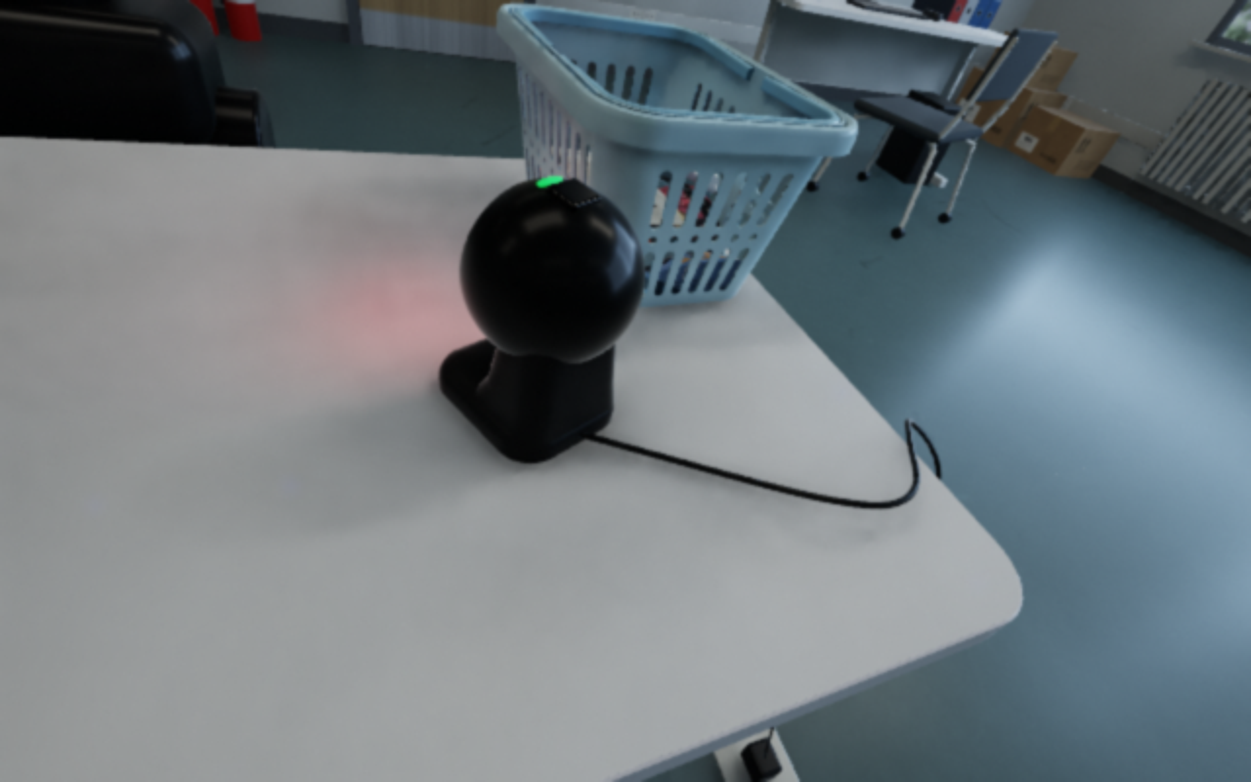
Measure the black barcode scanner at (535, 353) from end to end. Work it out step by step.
True size ≈ 15.4 cm
Endpoints: (514, 461), (571, 177)
Size in the image = √((571 − 514)² + (461 − 177)²) = 290 px
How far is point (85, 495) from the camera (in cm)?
27.4
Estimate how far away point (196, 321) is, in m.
0.372
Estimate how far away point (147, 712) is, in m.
0.217
